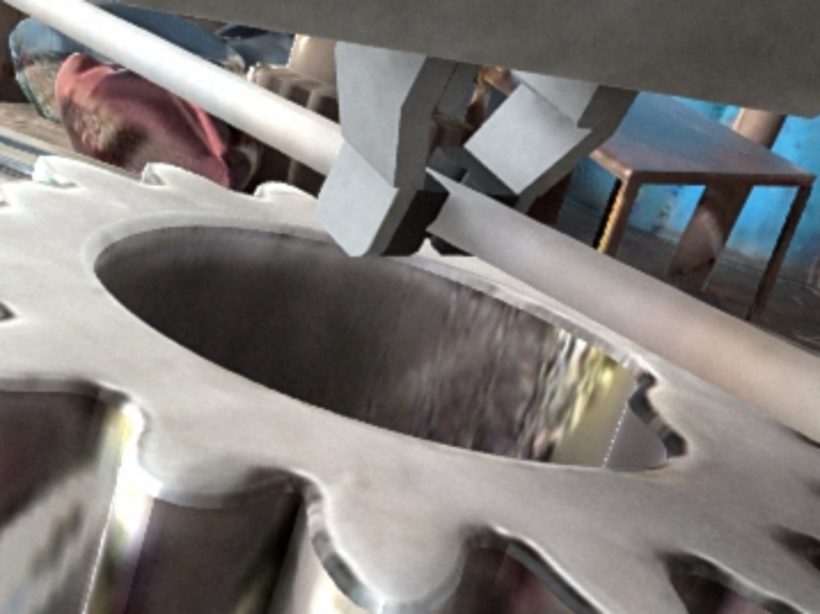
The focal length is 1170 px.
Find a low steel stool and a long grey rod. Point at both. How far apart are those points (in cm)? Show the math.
Low steel stool: at (674, 147), depth ≈ 99.4 cm
Long grey rod: at (752, 365), depth ≈ 17.8 cm
Offset in the image plane ≈ 26.7 cm
Depth offset = 99.4 − 17.8 = 81.6 cm
Straight-line distance = √(offset in the image plane² + depth offset²) = √(26.7² + 81.6²) = 85.9 cm
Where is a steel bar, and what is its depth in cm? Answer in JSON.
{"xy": [14, 156], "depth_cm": 74.8}
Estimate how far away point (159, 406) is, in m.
0.189
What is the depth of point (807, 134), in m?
1.369
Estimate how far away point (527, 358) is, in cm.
32.5
